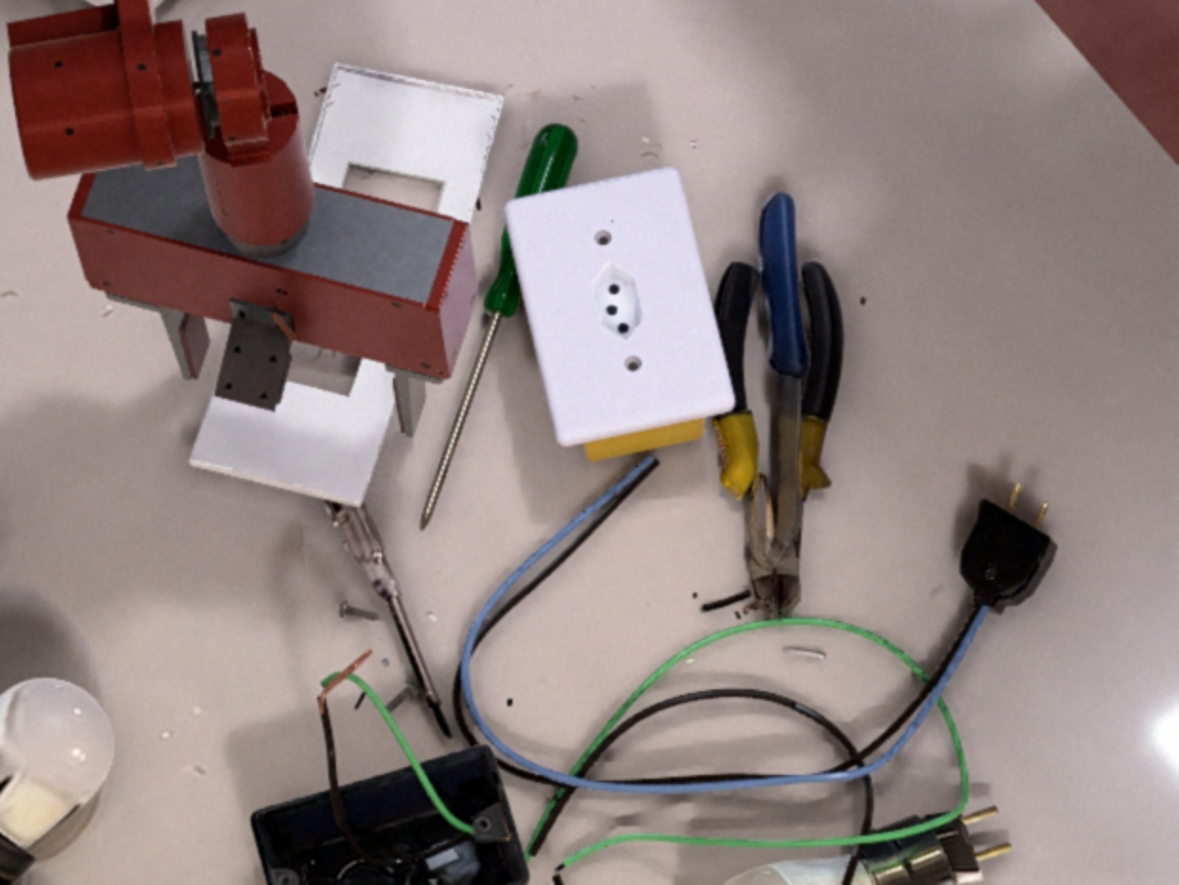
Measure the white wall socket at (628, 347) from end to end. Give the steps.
Physical size ≈ 12.0 cm
Edge pixels: (590, 182), (651, 447)
Size in pixels = sqrt((651 - 590)^2 + (447 - 182)^2) = 272 px
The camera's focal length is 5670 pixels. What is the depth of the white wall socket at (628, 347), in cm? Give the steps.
Distance from the camera = focal length * physical size / size in pixels = 5670 * 12.0 / 272 = 250.1 cm
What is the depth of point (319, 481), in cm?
249.9
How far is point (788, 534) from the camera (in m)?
2.475
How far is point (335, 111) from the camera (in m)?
2.592
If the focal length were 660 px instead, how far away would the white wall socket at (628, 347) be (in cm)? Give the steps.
Distance from the camera = focal length * physical size / size in pixels = 660 * 12.0 / 272 = 29.1 cm
